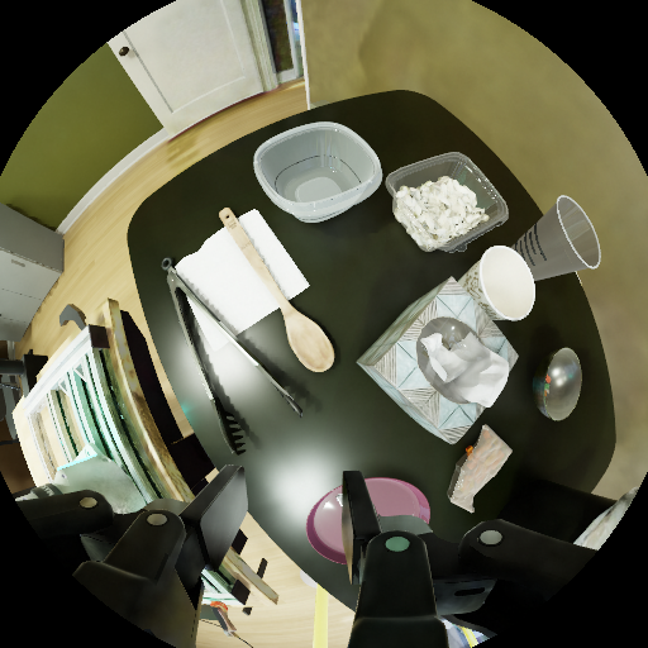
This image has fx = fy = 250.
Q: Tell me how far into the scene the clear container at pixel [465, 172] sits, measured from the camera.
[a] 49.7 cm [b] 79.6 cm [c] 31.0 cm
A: [c]
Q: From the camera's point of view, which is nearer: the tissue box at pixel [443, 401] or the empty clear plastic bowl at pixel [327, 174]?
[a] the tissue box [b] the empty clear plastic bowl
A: [a]
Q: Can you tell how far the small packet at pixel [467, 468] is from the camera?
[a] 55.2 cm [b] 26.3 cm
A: [b]
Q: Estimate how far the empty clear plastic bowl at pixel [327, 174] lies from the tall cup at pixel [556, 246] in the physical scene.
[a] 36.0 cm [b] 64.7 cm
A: [a]
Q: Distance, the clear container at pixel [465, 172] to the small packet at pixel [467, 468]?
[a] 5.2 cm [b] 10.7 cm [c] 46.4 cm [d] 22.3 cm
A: [c]
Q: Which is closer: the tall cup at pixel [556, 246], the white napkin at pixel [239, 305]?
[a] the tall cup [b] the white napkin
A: [a]
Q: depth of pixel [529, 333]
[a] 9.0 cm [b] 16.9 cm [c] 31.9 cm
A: [c]
